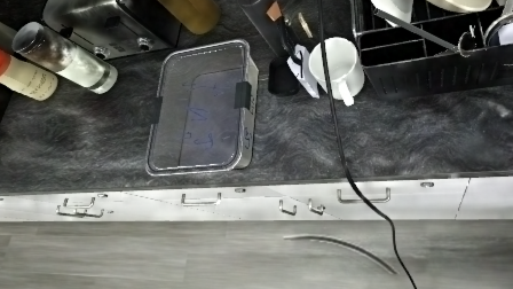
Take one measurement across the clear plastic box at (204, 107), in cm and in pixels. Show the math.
Actual span: about 20.9 cm
Edge pixels: (154, 104), (256, 112)
Span in pixels = sqrt((256 - 154)^2 + (112 - 104)^2) = 102 px
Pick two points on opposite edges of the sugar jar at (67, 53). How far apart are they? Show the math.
Actual span: about 7.9 cm
Edge pixels: (58, 73), (73, 42)
Span in pixels = sqrt((73 - 58)^2 + (73 - 42)^2) = 34 px
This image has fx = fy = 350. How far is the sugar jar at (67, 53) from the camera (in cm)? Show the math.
Depth = focal length * actual span / span in pixels = 350 * 7.9 / 34 = 81.3 cm
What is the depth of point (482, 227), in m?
1.25
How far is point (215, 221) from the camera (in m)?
1.60
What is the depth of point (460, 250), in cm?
124.0
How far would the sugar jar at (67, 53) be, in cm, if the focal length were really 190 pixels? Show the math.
Depth = focal length * actual span / span in pixels = 190 * 7.9 / 34 = 44.1 cm
